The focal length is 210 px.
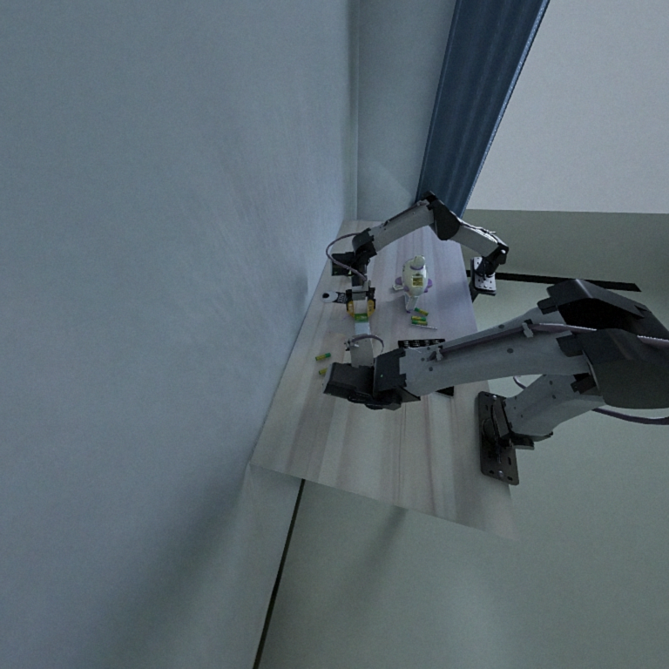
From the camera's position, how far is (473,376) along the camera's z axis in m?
0.255

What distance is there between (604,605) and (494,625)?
1.417 feet

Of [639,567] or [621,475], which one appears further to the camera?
[621,475]

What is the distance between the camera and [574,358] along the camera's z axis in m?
0.185

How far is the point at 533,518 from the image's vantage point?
0.936m

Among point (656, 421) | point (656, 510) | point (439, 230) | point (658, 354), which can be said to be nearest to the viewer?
point (658, 354)

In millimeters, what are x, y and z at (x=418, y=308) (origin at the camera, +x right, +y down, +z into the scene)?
(301, -92, 738)

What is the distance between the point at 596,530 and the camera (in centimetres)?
90.0

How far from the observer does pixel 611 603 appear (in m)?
0.788

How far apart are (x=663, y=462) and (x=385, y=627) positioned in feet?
4.997

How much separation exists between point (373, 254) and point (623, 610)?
1.615m

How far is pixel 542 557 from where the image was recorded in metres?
0.868

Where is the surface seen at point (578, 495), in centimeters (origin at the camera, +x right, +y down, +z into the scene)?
(114.9, 75.6, 97.1)

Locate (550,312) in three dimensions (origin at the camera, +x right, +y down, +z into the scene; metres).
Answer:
(0.214, -0.022, 0.204)

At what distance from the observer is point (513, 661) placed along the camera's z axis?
0.731 m

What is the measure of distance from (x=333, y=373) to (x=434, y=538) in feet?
3.635

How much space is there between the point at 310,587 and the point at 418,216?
4.806 feet

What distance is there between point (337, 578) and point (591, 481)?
127.4 centimetres

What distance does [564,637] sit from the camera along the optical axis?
0.752 meters

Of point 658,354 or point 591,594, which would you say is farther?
point 591,594

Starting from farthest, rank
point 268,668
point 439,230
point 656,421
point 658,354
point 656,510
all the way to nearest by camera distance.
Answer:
point 656,510, point 268,668, point 439,230, point 656,421, point 658,354

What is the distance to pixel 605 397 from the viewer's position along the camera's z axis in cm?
20.1

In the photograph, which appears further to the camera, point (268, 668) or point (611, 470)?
point (611, 470)
